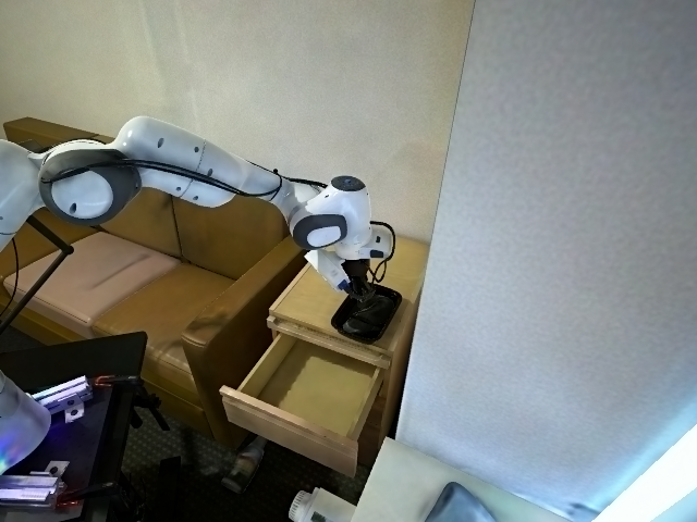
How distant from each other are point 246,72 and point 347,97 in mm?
404

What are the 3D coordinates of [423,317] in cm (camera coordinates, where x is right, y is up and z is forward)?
(11.1, -8.3, 57.2)

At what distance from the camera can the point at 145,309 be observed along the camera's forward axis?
1542 millimetres

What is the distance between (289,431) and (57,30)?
76.58 inches

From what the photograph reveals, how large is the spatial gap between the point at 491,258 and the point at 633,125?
19.0 cm

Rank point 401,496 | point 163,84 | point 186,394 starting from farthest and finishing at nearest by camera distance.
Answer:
point 163,84 > point 186,394 > point 401,496

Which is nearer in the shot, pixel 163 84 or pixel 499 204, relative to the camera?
pixel 499 204

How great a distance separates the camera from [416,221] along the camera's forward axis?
1.408 meters

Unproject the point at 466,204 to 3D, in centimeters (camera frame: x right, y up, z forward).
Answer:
(13.6, 6.5, 44.4)

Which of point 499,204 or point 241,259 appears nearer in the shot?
point 499,204

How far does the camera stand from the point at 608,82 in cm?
32.7

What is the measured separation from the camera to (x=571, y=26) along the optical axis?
318mm

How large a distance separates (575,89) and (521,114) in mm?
47

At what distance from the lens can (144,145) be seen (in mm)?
574

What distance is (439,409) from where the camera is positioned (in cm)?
67.7

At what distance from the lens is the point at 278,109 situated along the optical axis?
4.605 feet

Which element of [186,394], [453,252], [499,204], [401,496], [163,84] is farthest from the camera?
[163,84]

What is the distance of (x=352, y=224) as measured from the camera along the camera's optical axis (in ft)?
2.614

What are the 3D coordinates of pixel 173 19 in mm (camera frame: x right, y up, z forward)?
(-629, 872, 1387)

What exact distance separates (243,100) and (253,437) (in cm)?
134.0

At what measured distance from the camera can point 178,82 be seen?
1.537 meters

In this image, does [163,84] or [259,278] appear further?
[163,84]

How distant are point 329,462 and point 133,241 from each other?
1559mm
